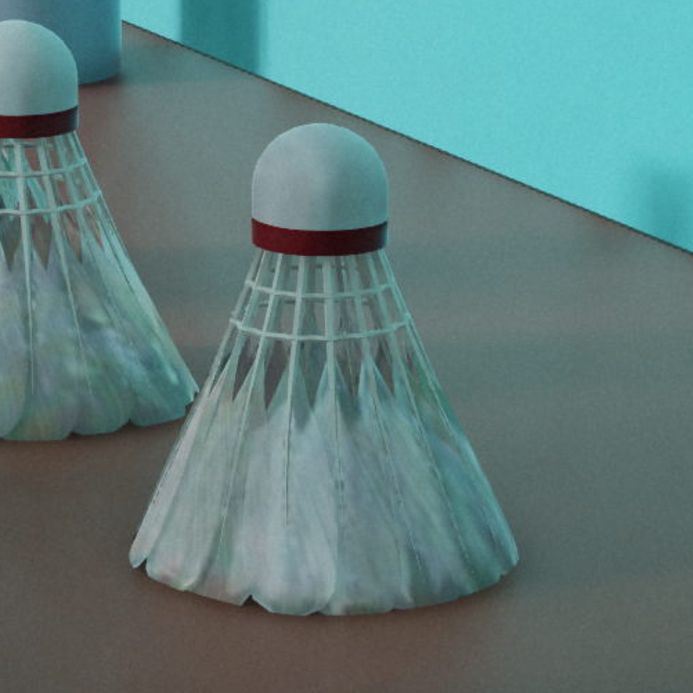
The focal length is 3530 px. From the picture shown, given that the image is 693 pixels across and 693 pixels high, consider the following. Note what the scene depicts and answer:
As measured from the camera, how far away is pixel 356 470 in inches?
22.14

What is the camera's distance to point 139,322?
663 millimetres

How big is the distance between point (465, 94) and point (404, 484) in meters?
0.337

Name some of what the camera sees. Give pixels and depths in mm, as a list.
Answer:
- shuttlecock (273, 447): 563 mm

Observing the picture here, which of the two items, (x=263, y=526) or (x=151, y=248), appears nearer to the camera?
(x=263, y=526)

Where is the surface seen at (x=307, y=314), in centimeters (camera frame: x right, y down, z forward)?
(-0.6, -0.5, 59.2)

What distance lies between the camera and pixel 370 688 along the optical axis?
0.526m

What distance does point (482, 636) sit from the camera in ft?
1.799

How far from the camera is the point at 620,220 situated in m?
0.828

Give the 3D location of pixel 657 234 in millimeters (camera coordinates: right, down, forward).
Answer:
(72, -26, 813)

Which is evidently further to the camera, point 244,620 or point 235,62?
point 235,62

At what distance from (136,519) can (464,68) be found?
0.311 metres

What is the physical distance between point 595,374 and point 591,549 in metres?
0.111

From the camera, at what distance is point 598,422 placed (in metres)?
0.665

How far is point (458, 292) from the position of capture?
0.760 meters

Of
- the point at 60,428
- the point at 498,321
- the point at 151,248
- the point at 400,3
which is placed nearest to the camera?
the point at 60,428

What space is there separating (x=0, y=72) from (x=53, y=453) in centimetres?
7.1

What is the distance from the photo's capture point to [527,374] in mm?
697
